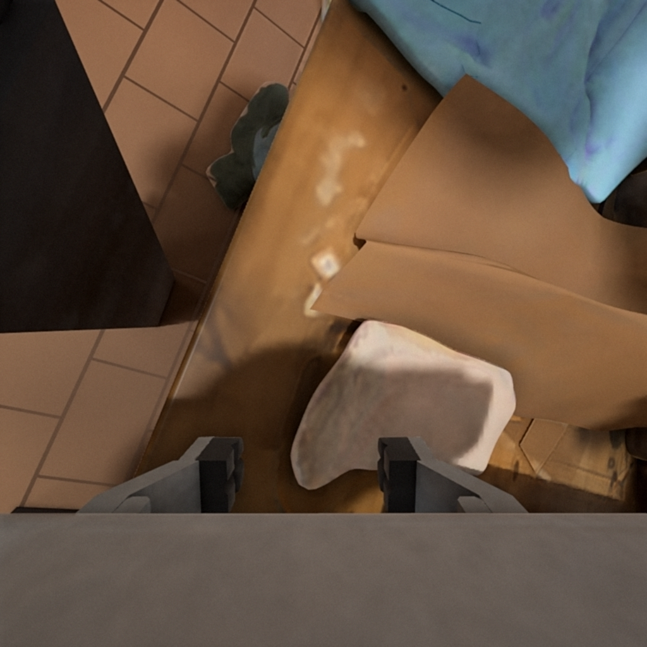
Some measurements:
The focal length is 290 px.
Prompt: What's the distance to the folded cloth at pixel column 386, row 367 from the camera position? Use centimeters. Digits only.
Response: 13.5

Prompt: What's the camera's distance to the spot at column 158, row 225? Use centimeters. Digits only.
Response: 77.1

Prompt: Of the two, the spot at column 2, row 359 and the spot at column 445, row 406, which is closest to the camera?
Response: spot at column 445, row 406

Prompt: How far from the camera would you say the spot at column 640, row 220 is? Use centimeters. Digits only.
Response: 31.4

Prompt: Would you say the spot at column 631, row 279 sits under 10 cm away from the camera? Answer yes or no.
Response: No

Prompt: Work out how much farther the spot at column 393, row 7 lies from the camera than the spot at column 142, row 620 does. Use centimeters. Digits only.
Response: 12.9

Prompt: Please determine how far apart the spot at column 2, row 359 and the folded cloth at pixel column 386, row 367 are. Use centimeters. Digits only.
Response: 90.8

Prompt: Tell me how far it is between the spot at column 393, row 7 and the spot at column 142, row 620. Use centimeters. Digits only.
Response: 25.9

